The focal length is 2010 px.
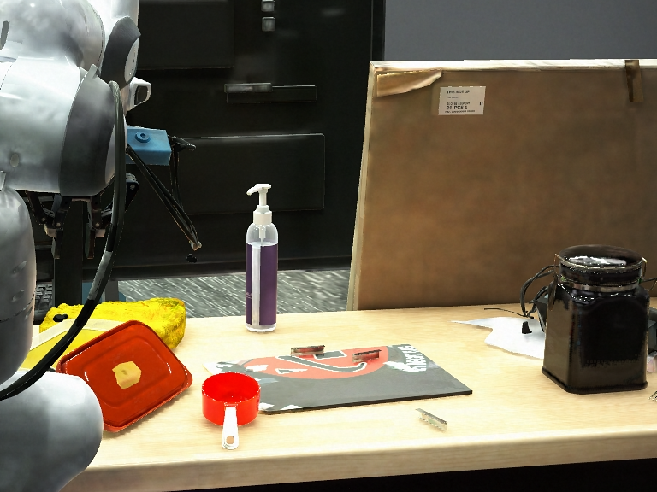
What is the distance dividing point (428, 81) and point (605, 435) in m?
0.651

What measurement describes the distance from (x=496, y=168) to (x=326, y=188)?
88.0 centimetres

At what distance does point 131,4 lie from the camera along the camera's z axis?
2.206 metres

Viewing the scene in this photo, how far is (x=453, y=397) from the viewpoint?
261.2cm

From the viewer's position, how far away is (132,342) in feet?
8.456

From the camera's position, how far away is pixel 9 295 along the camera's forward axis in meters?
1.760

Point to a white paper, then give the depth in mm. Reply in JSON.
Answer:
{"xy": [510, 332], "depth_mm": 2885}

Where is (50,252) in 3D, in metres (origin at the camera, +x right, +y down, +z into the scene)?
(-0.507, 0.012, 3.662)

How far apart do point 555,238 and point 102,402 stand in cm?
88.4

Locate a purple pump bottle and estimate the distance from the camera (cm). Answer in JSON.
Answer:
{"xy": [267, 282], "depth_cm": 286.1}

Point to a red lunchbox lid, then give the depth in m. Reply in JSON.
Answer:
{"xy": [132, 366], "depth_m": 2.538}

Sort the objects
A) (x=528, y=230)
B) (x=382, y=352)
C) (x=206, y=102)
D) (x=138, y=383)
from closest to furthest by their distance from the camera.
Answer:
1. (x=138, y=383)
2. (x=382, y=352)
3. (x=528, y=230)
4. (x=206, y=102)

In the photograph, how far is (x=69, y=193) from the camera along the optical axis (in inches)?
69.74

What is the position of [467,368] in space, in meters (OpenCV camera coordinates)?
(0.189, 0.167, 2.736)

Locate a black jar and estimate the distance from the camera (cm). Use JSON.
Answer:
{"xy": [599, 295], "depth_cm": 261.3}

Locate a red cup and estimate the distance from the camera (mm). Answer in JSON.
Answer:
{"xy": [227, 392], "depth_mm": 2535}

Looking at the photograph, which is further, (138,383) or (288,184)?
(288,184)

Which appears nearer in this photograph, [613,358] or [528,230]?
[613,358]

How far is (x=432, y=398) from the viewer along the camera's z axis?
2604 millimetres

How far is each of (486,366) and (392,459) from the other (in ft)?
1.200

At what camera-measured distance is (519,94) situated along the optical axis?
2936 millimetres

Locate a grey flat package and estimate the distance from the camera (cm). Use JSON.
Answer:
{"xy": [292, 388], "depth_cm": 261.7}

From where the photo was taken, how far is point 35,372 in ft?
5.856
